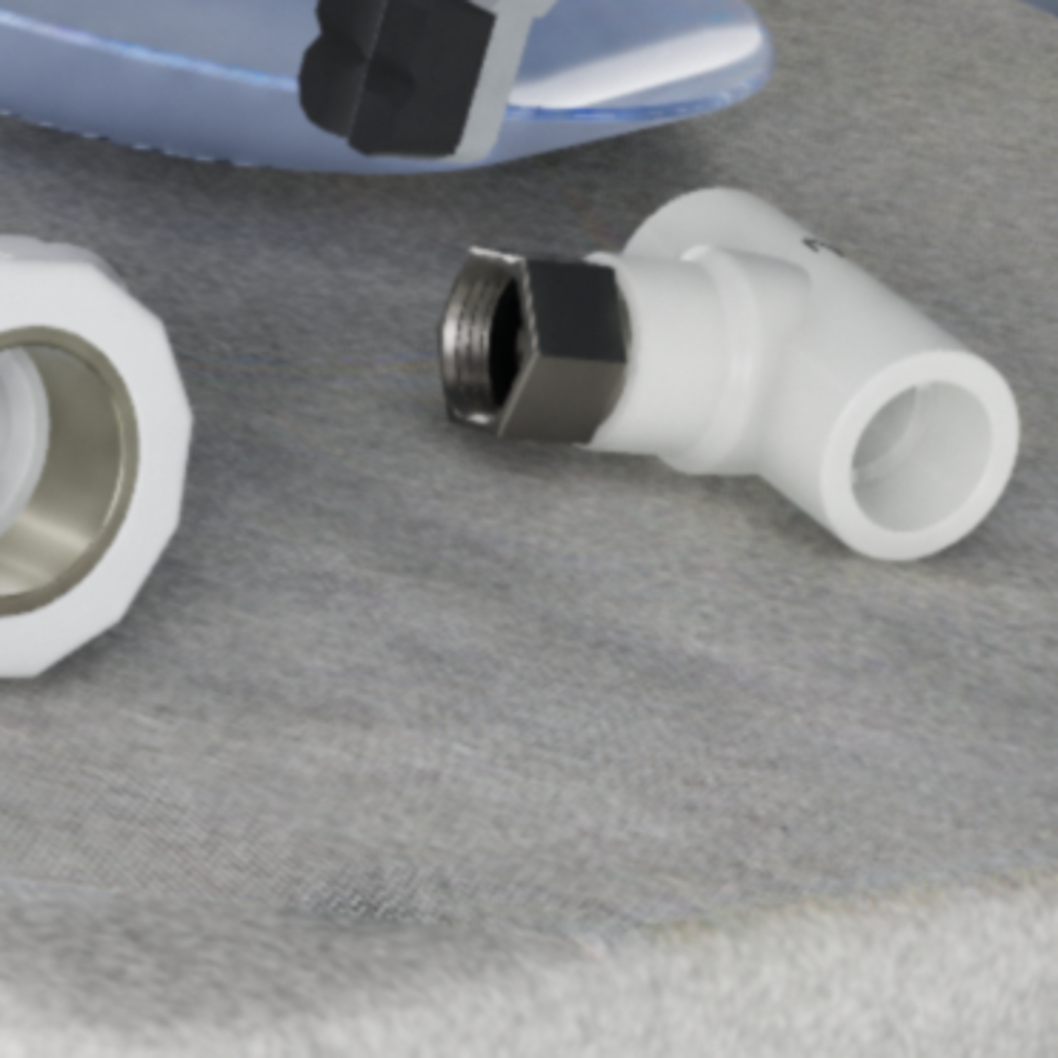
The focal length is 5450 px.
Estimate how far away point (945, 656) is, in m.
0.664
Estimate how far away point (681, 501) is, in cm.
69.5
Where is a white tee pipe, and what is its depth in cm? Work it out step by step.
Location: (776, 367)
Opposite edges: (463, 264), (1017, 440)
Size in the image = sqrt((1017 - 463)^2 + (440 - 264)^2) = 581 px
Actual size: about 7.4 cm
Distance = focal length * actual size / size in the image = 5450 * 7.4 / 581 = 69.4 cm
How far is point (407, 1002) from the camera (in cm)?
52.9
